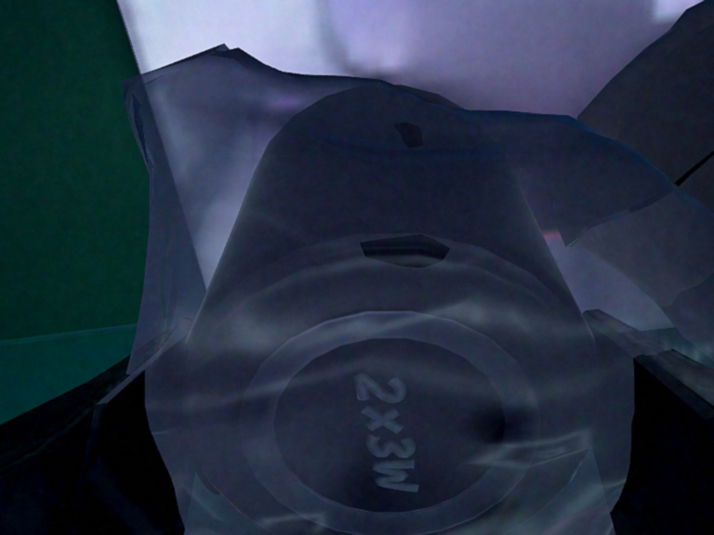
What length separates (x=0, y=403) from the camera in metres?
0.294

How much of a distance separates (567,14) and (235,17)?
9.7 cm

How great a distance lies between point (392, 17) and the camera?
0.660ft

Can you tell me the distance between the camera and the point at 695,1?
198mm

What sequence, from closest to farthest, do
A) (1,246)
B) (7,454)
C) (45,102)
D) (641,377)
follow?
(7,454) < (641,377) < (45,102) < (1,246)

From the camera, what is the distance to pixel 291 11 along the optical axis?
0.659 feet

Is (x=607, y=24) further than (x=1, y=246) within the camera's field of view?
No

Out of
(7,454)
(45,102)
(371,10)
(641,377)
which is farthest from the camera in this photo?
(45,102)

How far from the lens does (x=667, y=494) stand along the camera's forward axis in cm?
10.4

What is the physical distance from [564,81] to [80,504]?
18.0 cm

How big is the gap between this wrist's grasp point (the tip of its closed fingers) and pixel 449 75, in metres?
0.096

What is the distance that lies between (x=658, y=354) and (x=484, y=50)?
12.2 centimetres

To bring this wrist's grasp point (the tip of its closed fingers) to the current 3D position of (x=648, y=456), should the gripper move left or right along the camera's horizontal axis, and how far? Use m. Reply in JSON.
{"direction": "right", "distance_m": 0.041}

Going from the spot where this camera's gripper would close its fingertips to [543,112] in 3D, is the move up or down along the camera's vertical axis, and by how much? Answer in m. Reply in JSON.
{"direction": "up", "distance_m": 0.058}

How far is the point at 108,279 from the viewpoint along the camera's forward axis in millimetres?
260

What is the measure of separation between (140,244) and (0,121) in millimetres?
61

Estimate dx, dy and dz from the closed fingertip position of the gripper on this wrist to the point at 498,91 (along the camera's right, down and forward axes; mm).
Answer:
(38, -64, 67)

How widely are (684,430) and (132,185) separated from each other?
0.196m

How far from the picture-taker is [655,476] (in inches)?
4.26

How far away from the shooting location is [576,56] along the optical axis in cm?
20.6

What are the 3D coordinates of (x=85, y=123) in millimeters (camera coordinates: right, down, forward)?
(-90, -48, 227)

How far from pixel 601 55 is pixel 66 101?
17.0 centimetres

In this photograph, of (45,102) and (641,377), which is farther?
(45,102)

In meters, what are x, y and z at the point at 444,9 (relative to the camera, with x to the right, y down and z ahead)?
(0.026, -0.075, 0.200)

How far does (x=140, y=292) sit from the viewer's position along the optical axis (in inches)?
10.36

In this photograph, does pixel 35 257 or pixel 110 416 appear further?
pixel 35 257

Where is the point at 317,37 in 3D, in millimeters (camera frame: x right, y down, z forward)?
(-12, -69, 205)
